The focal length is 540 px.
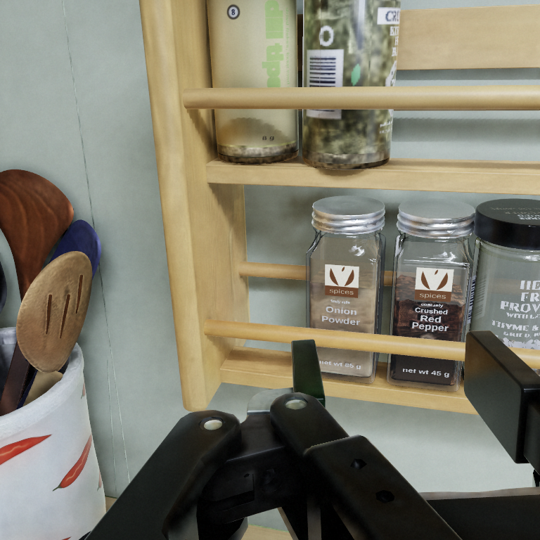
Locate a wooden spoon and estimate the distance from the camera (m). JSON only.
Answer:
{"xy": [47, 311], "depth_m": 0.328}

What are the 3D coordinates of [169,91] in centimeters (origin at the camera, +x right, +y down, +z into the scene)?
(-4.7, -8.3, 25.2)

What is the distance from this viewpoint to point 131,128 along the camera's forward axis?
368 millimetres

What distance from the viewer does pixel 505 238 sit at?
10.62 inches

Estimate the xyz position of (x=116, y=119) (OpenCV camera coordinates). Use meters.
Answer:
(-0.105, -0.102, 0.369)

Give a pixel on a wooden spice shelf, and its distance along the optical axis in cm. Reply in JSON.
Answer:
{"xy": [190, 105], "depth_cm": 26.0}

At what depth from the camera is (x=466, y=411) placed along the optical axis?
1.027ft

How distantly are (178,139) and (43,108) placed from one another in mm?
172

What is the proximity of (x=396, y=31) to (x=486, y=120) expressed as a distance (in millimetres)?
89

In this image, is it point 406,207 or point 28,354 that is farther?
point 28,354

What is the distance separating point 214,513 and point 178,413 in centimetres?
35.8

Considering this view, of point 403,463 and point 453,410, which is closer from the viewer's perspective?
point 453,410

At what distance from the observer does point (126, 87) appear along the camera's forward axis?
358 millimetres

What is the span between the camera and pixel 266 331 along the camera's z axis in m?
0.303

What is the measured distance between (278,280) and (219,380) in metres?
0.084

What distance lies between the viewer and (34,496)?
37.2cm

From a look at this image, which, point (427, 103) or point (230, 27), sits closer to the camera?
point (427, 103)

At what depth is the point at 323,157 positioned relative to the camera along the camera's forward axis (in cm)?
27.3

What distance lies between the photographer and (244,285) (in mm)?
383
